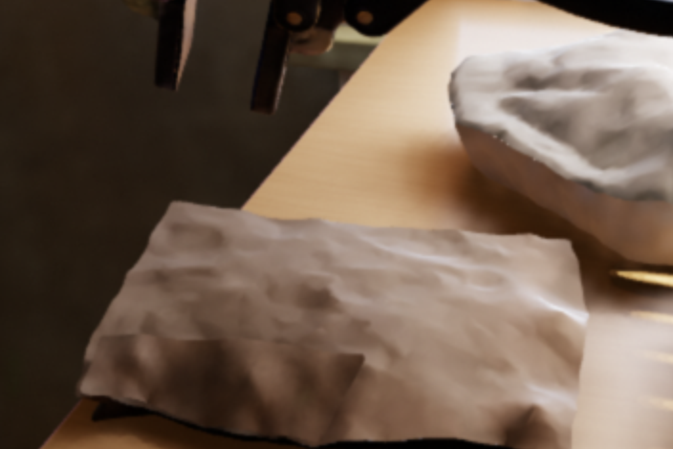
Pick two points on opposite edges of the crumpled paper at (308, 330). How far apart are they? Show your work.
Real size ≈ 16.2 cm
Edge pixels: (105, 312), (582, 356)
Size in the image = √((582 - 105)² + (356 - 312)²) = 479 px
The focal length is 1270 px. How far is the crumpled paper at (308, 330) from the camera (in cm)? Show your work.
Distance from the camera = focal length × real size / size in the image = 1270 × 16.2 / 479 = 43.0 cm
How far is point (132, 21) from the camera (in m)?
0.925
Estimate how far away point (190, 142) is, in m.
0.957
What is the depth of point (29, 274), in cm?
107.6
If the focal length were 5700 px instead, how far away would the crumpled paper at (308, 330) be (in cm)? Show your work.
Distance from the camera = focal length × real size / size in the image = 5700 × 16.2 / 479 = 192.8 cm
